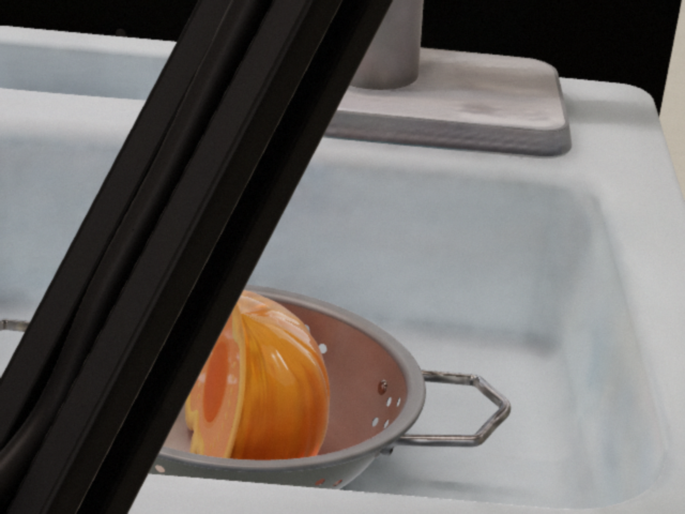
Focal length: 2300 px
**Say which is more distant from the camera: the spot at pixel [223, 13] or the spot at pixel [619, 175].**
The spot at pixel [619, 175].

**At what distance from the camera does the spot at pixel [515, 241] appear? Measure in centimeters.**
68.5 cm.

**How far does the camera sit from the spot at pixel [210, 502]? Measure in centimeters.**
50.5 cm.

**Depth difference? the spot at pixel [441, 164] vs. the spot at pixel [63, 354]. Measure in centimeters.**
32.6 cm.

